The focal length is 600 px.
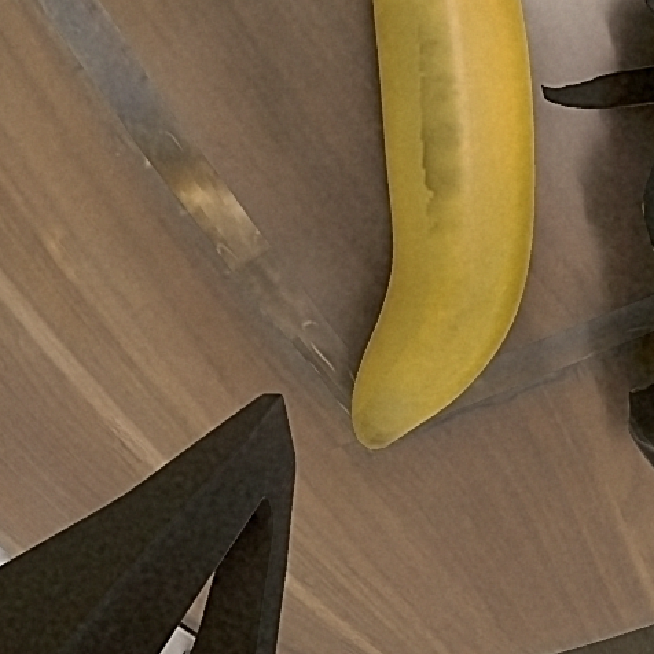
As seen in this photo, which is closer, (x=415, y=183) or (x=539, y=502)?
(x=415, y=183)

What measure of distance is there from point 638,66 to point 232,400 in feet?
0.601

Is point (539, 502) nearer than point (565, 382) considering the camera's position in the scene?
No

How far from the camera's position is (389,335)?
171 millimetres

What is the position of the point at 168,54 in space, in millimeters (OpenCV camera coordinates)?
(-50, -80, 163)

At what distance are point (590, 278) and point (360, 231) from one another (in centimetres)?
7.6

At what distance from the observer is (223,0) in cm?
15.3

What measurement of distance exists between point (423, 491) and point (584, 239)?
0.127 meters

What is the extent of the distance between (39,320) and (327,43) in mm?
155

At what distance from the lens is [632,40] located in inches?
5.45

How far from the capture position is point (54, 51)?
16.7 centimetres

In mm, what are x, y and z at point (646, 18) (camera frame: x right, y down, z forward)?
(85, -88, 134)

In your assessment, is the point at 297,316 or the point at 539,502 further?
the point at 539,502

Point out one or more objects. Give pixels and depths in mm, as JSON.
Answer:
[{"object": "yellow banana", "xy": [449, 122], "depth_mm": 130}]

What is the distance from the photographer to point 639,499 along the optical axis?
23.1cm

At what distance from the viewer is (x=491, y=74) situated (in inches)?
4.92

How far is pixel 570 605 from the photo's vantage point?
0.281 meters

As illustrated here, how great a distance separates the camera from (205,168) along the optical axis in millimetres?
181
